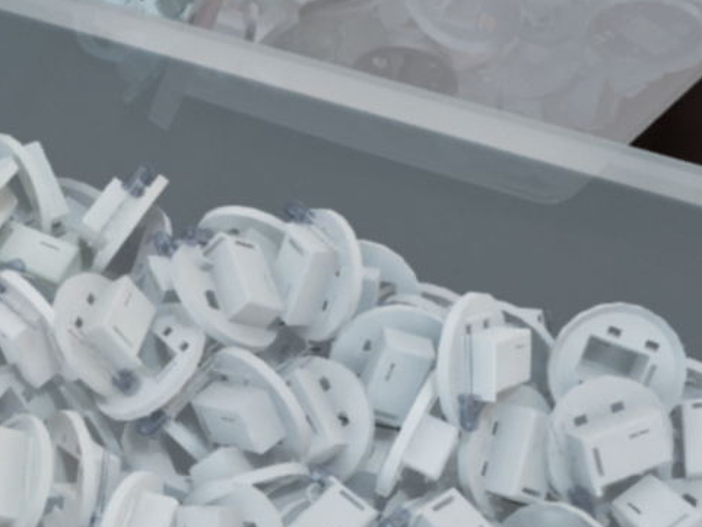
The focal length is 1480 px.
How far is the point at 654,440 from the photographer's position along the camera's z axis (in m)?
0.352

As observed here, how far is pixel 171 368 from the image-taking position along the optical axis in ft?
1.164

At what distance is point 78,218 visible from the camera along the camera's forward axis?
401mm

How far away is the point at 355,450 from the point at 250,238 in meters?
0.064

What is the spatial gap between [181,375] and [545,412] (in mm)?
91

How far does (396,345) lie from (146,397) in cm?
6.1

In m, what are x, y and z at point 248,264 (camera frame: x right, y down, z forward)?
(-0.025, 0.000, 0.364)

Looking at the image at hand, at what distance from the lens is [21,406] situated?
36.9cm

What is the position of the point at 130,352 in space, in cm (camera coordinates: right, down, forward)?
(-5.3, 2.1, 35.3)

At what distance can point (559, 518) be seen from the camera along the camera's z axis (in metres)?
0.351

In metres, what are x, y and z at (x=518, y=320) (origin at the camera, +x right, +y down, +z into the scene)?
(0.041, 0.014, 0.371)

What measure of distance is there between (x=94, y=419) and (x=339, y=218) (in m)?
0.078

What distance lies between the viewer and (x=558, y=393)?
1.205 ft

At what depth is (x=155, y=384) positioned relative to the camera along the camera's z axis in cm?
35.3

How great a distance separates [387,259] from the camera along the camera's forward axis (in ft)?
1.241

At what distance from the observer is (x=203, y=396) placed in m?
0.357

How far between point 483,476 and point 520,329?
0.037 m
